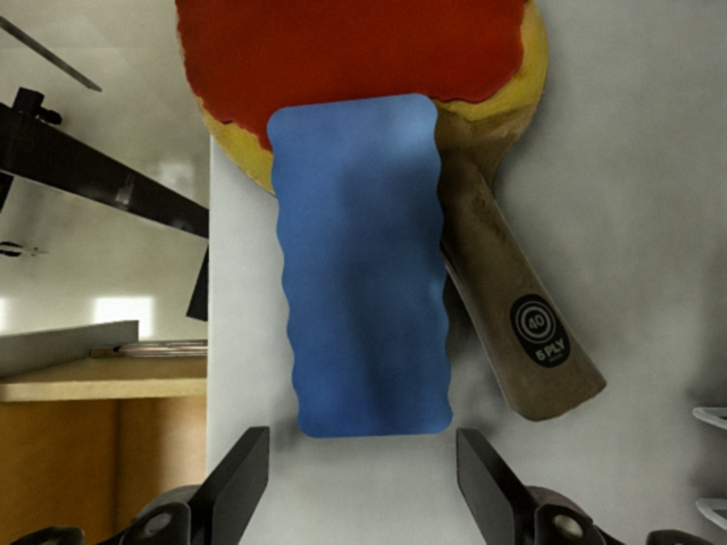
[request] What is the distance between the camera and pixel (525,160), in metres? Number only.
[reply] 0.116
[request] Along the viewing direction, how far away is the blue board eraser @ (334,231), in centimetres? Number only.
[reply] 8.0
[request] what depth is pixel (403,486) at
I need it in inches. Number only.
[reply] 4.2
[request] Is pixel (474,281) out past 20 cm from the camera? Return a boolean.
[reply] false
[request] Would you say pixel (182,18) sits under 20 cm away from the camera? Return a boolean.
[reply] true
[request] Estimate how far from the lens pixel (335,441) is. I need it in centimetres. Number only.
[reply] 10.6
